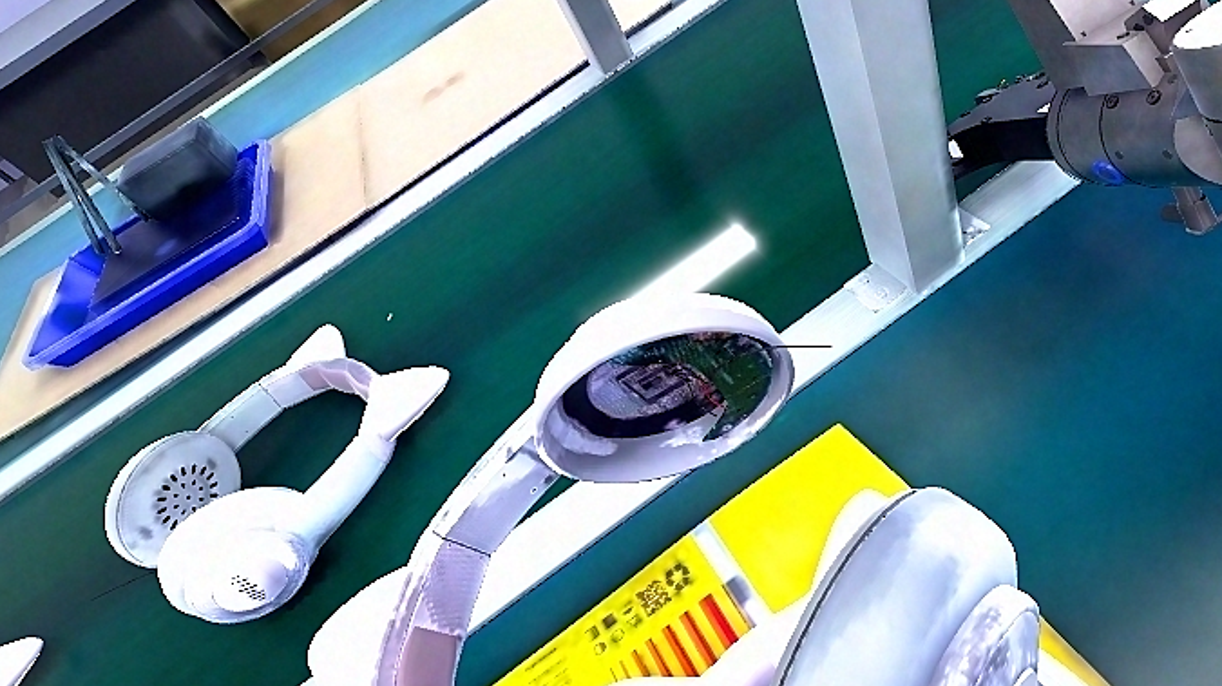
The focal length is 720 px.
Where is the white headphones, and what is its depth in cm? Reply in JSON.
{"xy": [243, 567], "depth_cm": 43.9}
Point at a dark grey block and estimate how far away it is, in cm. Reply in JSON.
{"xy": [190, 200], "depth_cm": 84.5}
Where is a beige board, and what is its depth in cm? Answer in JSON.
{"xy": [319, 163], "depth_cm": 88.2}
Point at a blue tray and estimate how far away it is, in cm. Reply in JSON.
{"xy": [66, 326], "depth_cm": 83.6}
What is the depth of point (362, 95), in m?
0.96
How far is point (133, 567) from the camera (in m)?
0.57
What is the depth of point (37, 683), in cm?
53.3
